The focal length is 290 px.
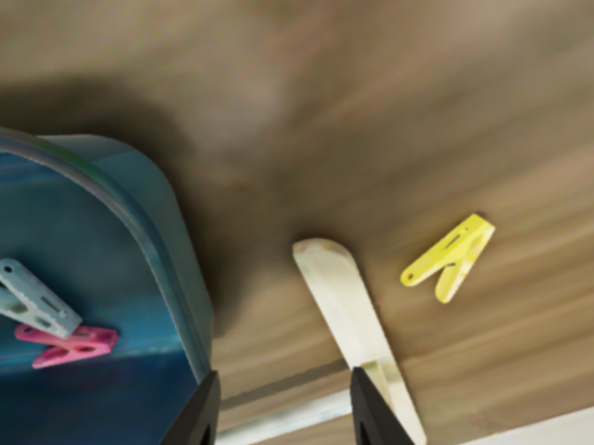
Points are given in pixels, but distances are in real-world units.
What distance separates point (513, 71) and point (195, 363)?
0.192m

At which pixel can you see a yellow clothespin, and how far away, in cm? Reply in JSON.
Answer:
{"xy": [473, 229], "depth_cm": 16.3}

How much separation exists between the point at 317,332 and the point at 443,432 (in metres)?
0.166

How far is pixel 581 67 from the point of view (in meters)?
0.137

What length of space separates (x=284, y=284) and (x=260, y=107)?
107 mm

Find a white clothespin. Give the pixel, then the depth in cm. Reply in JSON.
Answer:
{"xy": [29, 305], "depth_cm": 16.3}

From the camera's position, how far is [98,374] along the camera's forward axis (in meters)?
0.189

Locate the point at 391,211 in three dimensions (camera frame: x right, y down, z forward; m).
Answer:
(0.053, -0.007, 0.167)

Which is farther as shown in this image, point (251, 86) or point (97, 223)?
point (97, 223)

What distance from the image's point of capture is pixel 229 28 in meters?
0.122

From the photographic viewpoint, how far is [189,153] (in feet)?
0.479

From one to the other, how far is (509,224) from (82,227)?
24.2 centimetres

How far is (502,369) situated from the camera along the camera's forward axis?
23.4 cm

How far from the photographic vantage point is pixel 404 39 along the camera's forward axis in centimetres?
12.8

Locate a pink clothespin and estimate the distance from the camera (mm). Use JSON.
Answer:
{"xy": [77, 350], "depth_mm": 182}

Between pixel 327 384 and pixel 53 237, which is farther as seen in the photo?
pixel 327 384

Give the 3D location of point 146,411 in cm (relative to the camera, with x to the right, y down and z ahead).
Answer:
(-8.5, 10.6, 16.9)

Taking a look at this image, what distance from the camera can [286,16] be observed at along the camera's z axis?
12.1cm

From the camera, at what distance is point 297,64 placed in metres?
0.130

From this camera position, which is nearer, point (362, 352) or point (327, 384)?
point (362, 352)
